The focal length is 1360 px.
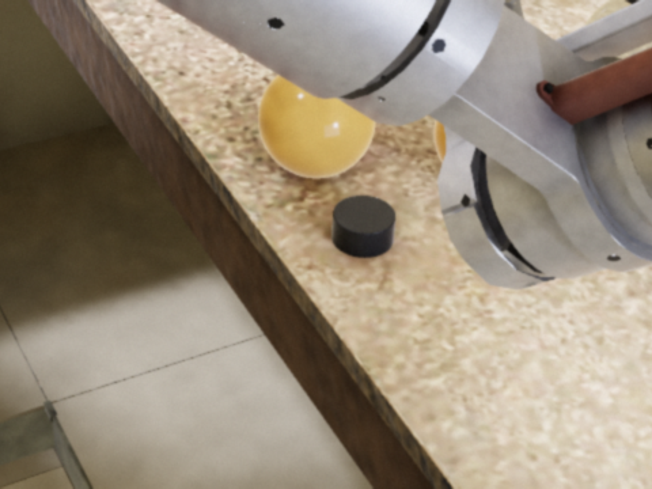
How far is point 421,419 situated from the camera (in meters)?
0.77

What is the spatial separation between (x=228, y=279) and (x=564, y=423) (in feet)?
1.07

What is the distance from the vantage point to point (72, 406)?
183.2 centimetres

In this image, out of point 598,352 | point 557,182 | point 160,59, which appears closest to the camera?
point 557,182

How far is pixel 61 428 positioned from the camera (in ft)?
5.91

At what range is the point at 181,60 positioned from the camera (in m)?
1.06

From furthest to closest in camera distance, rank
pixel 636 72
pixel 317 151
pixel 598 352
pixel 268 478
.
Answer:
pixel 268 478 → pixel 317 151 → pixel 598 352 → pixel 636 72

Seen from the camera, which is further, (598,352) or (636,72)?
(598,352)

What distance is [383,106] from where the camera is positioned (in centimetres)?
46.9

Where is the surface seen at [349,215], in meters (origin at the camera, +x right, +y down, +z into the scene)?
(0.016, -0.019, 0.884)

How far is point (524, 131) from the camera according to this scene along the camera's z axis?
497 mm

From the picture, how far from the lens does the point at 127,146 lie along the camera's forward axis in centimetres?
230.7

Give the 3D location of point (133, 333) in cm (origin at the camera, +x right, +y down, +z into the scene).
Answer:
(-27.6, 12.8, 195.0)

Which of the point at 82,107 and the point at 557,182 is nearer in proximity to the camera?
the point at 557,182

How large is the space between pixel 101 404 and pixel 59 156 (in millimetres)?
583

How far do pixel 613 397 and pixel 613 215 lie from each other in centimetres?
30.2

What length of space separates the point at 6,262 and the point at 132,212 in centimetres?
22.1

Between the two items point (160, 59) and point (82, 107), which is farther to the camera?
point (82, 107)

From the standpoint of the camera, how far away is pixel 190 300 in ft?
6.59

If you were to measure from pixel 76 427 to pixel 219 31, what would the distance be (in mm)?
1429

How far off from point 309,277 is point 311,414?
1.00 metres

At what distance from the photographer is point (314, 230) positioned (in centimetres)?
90.3

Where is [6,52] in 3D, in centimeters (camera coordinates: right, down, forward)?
(-51.4, -30.9, 218.6)
